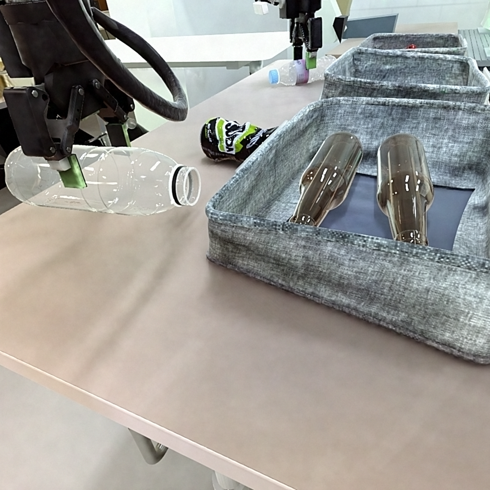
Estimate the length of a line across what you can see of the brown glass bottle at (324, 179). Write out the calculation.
Actual size ≈ 5.0 cm
Endpoints: (304, 171), (348, 189)
Size in pixels = sqrt((348 - 304)^2 + (189 - 171)^2) = 48 px
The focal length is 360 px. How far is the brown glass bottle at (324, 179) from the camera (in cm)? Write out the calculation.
Distance = focal length * actual size / size in pixels = 360 * 5.0 / 48 = 37.5 cm
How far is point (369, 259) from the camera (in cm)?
24.2
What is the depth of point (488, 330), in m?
0.223
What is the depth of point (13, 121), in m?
0.314
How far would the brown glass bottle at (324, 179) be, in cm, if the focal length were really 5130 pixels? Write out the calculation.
Distance = focal length * actual size / size in pixels = 5130 * 5.0 / 48 = 534.4 cm
